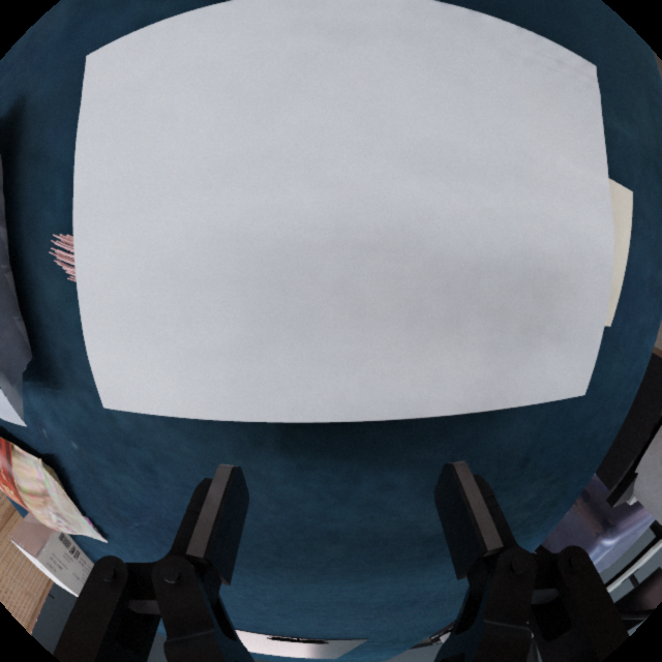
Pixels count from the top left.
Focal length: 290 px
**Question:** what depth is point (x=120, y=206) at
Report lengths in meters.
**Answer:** 0.074 m.

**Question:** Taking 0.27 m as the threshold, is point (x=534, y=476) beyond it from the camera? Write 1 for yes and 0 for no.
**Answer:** 0

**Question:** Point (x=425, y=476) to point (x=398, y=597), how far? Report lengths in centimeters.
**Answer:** 20.3 cm.

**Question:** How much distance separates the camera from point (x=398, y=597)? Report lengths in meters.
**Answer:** 0.203 m.

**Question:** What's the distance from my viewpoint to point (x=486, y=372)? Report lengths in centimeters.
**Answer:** 9.1 cm.

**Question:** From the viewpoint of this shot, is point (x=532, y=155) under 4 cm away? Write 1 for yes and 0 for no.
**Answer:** 0

